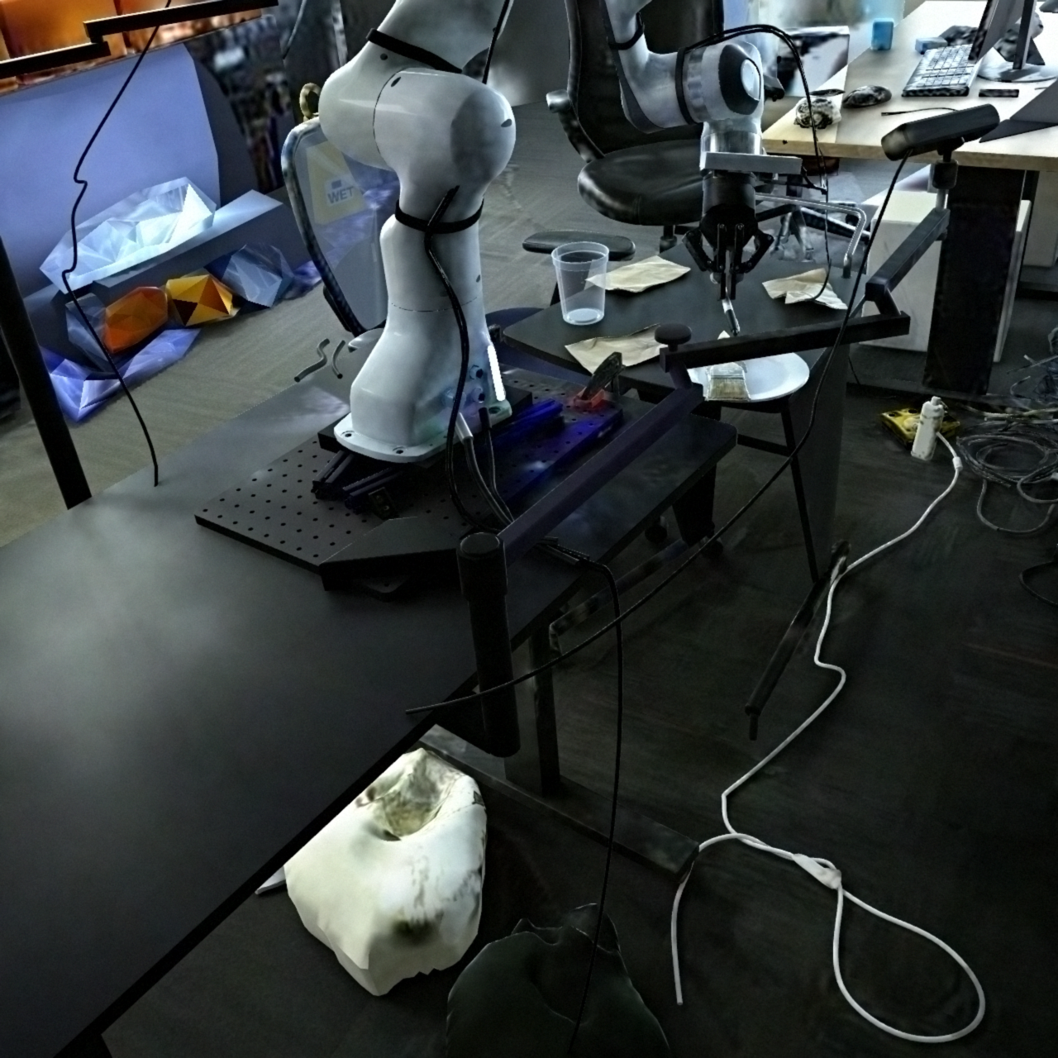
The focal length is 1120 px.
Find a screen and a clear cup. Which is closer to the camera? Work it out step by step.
Screen: pixel (1004, 72), depth: about 281.3 cm
Clear cup: pixel (588, 297), depth: about 180.6 cm
Compare the depths: 180.6 < 281.3
Answer: clear cup
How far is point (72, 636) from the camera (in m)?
1.13
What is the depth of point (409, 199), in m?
1.18
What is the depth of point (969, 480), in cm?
266.1
